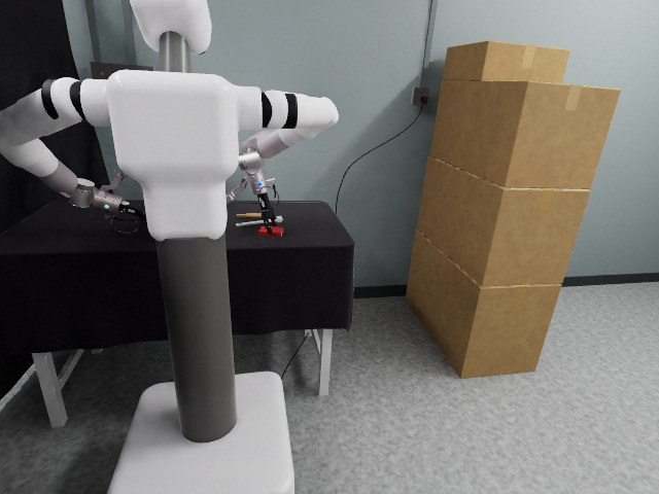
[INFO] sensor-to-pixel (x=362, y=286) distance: 257 centimetres
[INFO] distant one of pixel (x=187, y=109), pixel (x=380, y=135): pixel (x=380, y=135)
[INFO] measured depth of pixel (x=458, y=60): 192 centimetres
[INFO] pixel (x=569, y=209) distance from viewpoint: 165 centimetres
